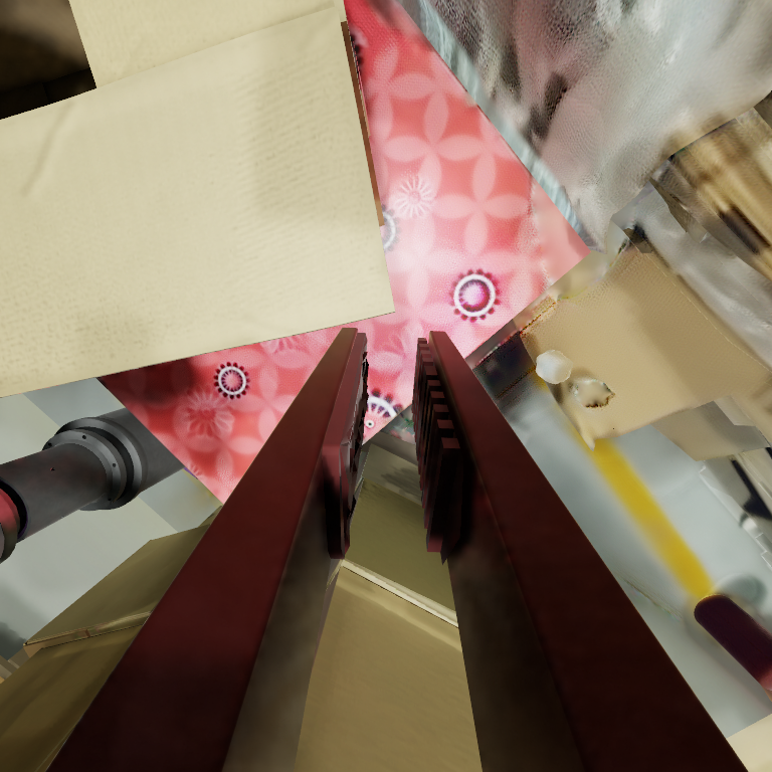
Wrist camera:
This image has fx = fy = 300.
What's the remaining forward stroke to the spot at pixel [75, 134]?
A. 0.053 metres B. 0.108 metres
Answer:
B. 0.108 metres
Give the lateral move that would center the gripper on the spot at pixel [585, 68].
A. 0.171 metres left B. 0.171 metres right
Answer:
B. 0.171 metres right
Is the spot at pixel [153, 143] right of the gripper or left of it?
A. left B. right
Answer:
A. left
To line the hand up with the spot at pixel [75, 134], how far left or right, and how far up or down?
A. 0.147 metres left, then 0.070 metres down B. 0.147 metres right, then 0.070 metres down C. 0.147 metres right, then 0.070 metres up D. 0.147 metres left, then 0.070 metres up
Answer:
D. 0.147 metres left, then 0.070 metres up
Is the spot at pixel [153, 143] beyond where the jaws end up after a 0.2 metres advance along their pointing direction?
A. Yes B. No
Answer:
B. No
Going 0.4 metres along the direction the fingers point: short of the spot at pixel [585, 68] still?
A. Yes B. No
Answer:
B. No
